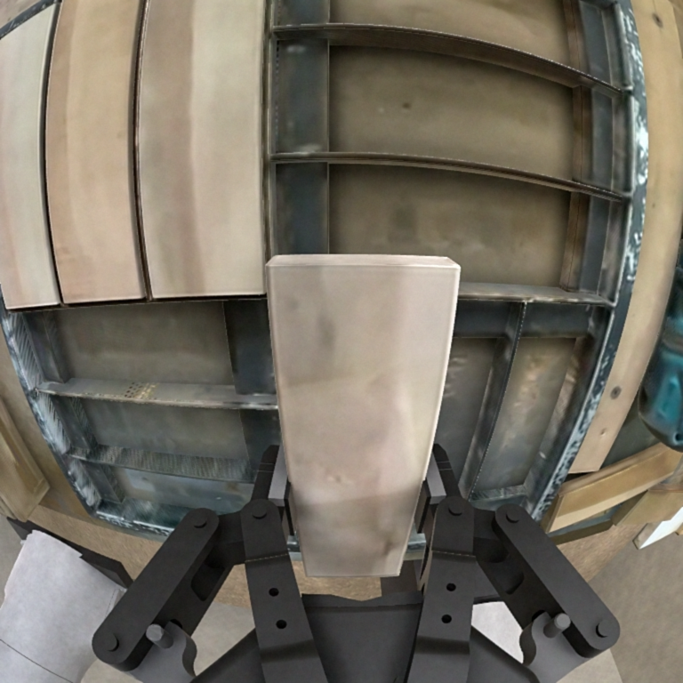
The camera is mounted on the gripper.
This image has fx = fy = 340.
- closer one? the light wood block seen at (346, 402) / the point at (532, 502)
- The light wood block seen at (346, 402) sits closer.
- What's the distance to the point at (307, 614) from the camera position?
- Looks like 6 cm.
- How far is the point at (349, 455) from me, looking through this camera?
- About 10 cm.
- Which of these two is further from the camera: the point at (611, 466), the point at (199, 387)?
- The point at (611, 466).
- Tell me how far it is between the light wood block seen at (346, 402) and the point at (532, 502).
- The distance is about 16 cm.
